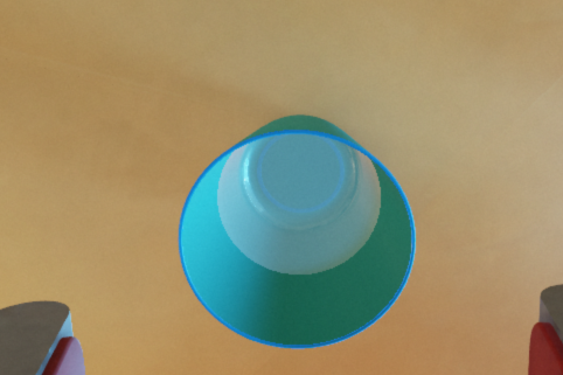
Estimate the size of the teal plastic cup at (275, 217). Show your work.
Real span ≈ 8.3 cm
Endpoints: (216, 158), (377, 320)
Span in pixels = √((377 − 216)² + (320 − 158)²) = 228 px
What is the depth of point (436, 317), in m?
0.292
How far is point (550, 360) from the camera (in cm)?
10.9
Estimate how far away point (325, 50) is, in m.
0.254
